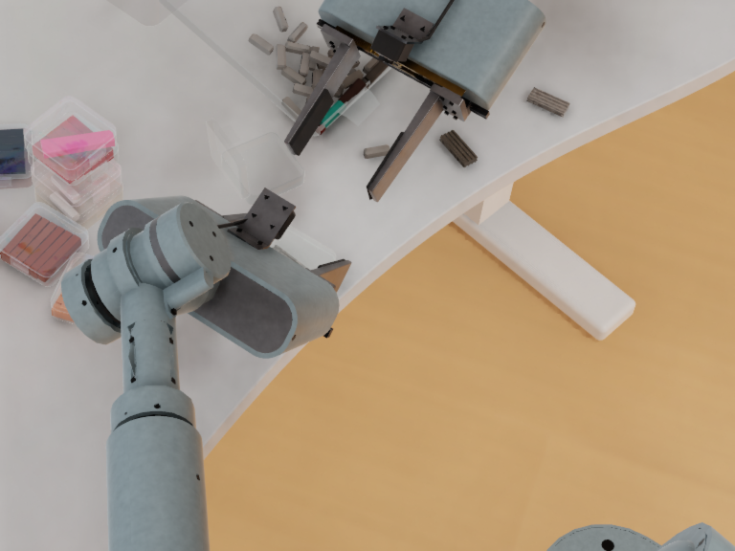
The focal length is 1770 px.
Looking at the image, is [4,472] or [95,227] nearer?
[4,472]

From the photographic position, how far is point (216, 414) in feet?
4.28

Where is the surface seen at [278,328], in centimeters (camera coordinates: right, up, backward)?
(-5.9, -3.5, -118.3)

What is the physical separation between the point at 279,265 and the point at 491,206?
108.6 centimetres

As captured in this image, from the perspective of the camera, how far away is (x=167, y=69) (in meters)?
1.50

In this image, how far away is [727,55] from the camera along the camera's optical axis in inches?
61.37

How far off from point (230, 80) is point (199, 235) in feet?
1.55

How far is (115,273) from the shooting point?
1.04 metres

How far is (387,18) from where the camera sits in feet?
4.46

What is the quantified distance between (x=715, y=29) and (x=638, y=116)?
0.12 m

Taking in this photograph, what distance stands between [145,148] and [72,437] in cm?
27.5

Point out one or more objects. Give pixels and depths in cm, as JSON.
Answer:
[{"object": "clear container", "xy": [246, 169], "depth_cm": 137.0}]

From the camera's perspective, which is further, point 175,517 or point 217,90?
point 217,90

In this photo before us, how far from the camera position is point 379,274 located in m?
1.41

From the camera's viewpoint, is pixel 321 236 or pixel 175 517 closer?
pixel 175 517

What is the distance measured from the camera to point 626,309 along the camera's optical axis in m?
2.25

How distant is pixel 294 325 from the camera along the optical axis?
1.18 m

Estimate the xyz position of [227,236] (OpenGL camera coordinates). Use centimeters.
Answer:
(-9.8, 2.7, -123.8)
